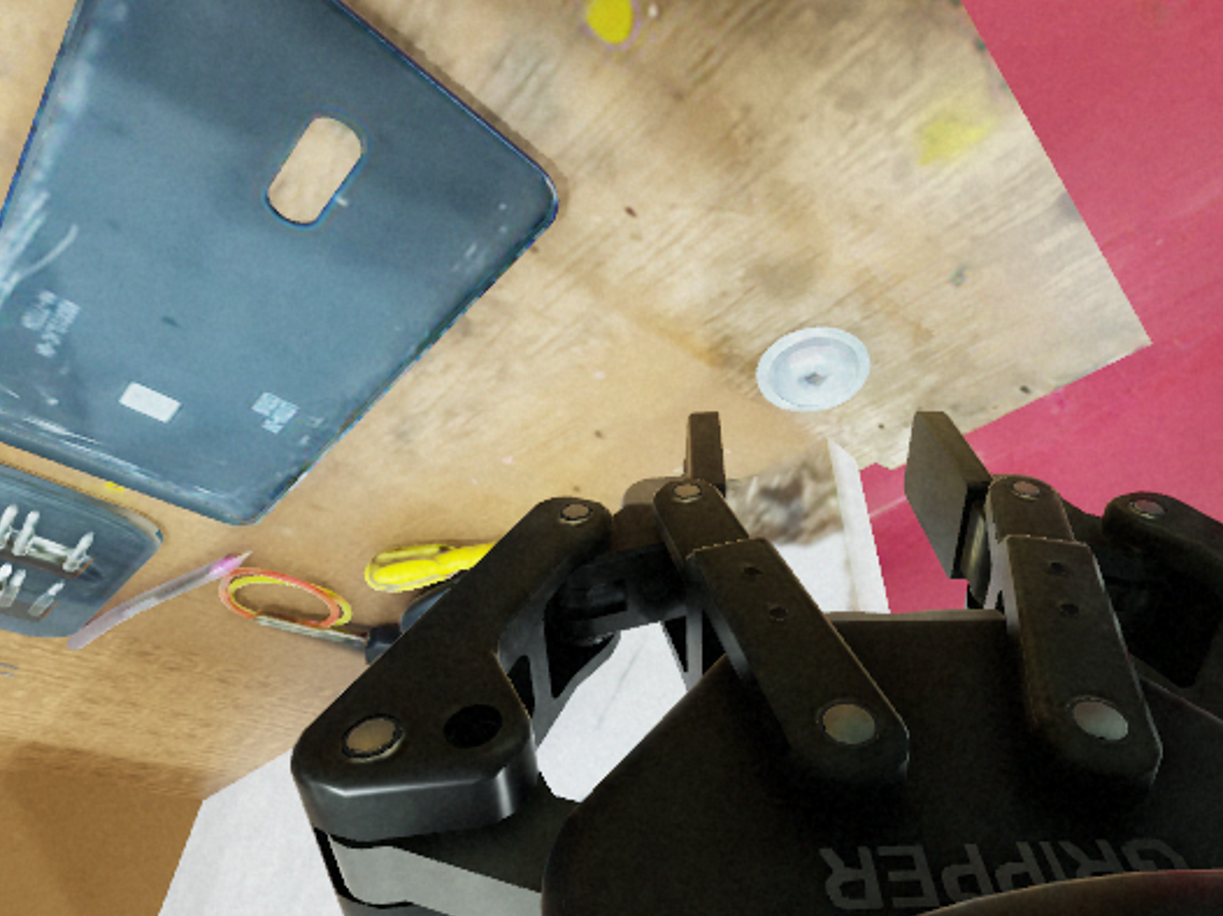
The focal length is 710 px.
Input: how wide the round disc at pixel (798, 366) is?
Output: 3.1 centimeters.
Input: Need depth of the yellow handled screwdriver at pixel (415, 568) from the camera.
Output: 24.2 centimeters.
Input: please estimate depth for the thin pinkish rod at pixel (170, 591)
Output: 25.6 centimeters.
